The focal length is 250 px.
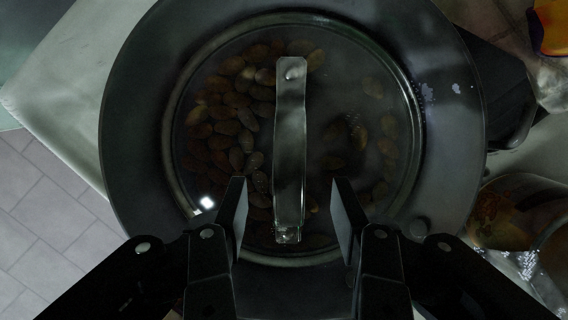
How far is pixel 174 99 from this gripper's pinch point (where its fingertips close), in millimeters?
90

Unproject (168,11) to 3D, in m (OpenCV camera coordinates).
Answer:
(-0.055, -0.070, 0.120)

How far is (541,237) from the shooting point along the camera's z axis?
0.542 feet

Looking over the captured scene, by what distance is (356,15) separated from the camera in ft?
0.455

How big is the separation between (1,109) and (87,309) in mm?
320

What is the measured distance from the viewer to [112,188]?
0.459ft

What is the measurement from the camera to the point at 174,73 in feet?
0.490

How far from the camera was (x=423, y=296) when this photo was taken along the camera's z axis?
8.3 cm

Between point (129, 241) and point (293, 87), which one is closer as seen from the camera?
point (129, 241)

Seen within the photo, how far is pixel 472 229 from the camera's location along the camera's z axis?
224 millimetres

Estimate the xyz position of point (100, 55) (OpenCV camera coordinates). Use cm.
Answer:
(-13.9, -7.9, 19.2)

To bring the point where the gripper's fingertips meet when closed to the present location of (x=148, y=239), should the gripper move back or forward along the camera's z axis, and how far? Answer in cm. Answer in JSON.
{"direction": "back", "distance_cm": 5.0}

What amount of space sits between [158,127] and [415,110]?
159mm

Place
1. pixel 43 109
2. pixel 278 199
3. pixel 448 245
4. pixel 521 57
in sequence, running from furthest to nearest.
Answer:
pixel 43 109 → pixel 521 57 → pixel 278 199 → pixel 448 245

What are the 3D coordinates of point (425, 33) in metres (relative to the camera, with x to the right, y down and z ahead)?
(0.071, -0.064, 0.127)

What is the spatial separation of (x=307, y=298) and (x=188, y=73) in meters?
0.166

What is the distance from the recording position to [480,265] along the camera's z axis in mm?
73

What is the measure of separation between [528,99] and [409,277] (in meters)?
0.174

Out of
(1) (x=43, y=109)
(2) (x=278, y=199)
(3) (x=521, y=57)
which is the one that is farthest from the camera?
(1) (x=43, y=109)

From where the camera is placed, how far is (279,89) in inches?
5.54

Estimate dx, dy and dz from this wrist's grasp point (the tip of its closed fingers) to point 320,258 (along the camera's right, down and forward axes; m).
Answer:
(0.024, 0.057, 0.054)

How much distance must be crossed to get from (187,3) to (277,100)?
62 millimetres

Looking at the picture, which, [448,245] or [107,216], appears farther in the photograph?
[107,216]

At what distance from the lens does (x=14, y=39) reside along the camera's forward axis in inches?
8.05

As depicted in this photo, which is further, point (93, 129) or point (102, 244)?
point (102, 244)

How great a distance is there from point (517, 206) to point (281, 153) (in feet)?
0.630

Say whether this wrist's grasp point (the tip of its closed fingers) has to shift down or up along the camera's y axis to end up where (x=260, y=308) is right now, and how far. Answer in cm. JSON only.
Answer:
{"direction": "down", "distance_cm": 8.4}
